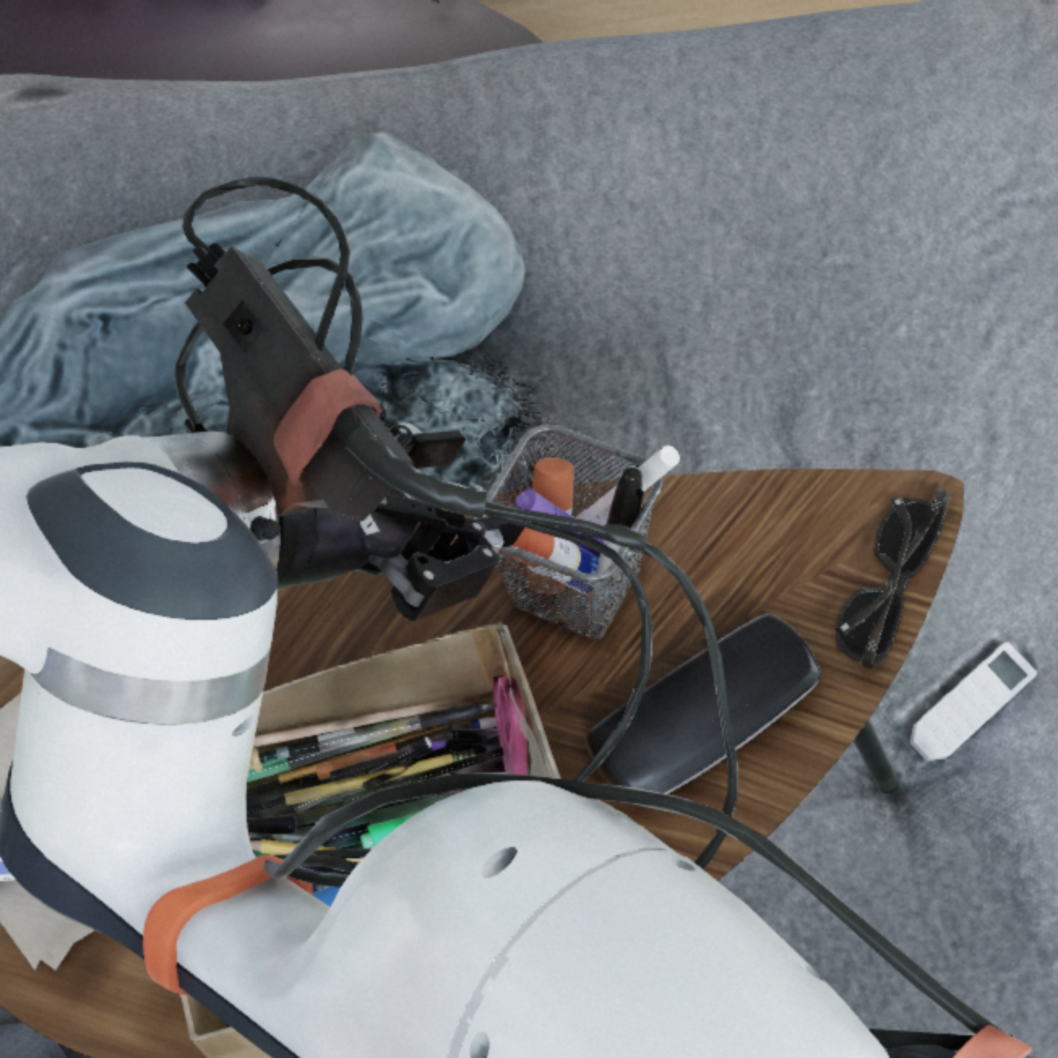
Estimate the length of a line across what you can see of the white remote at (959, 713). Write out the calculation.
Actual span ~ 13.9 cm
Edge pixels: (918, 752), (1022, 656)
Span in pixels = sqrt((1022 - 918)**2 + (752 - 656)**2) = 142 px
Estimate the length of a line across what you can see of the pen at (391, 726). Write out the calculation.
Actual span ~ 14.5 cm
Edge pixels: (264, 755), (492, 704)
Span in pixels = sqrt((492 - 264)**2 + (755 - 704)**2) = 234 px
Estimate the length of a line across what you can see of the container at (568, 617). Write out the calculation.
Actual span ~ 8.2 cm
Edge pixels: (504, 584), (621, 604)
Span in pixels = sqrt((621 - 504)**2 + (604 - 584)**2) = 119 px
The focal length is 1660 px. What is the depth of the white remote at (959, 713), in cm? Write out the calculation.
Distance from the camera = focal length * actual span / span in pixels = 1660 * 13.9 / 142 = 162.5 cm
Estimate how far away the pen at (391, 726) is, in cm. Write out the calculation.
Distance from the camera = focal length * actual span / span in pixels = 1660 * 14.5 / 234 = 102.9 cm
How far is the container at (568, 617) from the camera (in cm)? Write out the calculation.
Distance from the camera = focal length * actual span / span in pixels = 1660 * 8.2 / 119 = 114.4 cm
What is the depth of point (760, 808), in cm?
105.0
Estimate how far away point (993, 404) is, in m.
1.73
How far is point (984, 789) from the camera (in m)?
1.56
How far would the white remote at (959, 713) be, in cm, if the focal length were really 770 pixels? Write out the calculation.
Distance from the camera = focal length * actual span / span in pixels = 770 * 13.9 / 142 = 75.4 cm
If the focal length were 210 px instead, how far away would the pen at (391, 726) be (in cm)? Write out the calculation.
Distance from the camera = focal length * actual span / span in pixels = 210 * 14.5 / 234 = 13.0 cm
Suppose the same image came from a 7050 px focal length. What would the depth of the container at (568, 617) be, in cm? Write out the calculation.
Distance from the camera = focal length * actual span / span in pixels = 7050 * 8.2 / 119 = 485.8 cm
